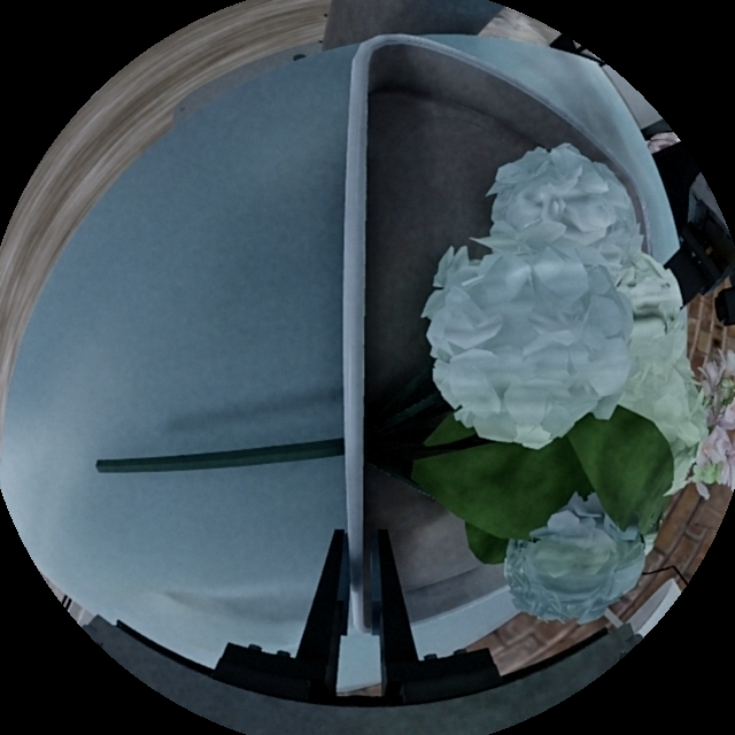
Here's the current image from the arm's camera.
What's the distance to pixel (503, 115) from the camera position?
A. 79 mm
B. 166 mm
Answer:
A
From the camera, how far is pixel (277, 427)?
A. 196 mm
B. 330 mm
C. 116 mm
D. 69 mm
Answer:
C
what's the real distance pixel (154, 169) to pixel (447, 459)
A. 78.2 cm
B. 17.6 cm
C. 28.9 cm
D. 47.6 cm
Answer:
B
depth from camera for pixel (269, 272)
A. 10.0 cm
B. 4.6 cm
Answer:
A
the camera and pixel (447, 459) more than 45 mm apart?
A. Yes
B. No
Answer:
A
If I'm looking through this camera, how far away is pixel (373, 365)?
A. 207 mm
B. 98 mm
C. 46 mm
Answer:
B
